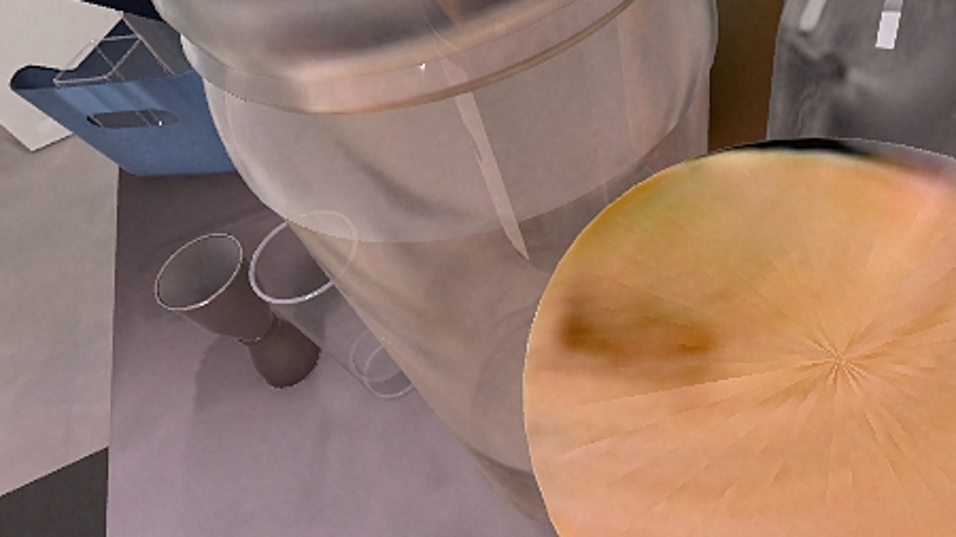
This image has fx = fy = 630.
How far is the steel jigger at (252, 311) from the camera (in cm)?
33.1
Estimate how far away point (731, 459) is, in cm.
7.9
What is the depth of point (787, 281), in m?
0.093
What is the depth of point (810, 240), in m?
0.096
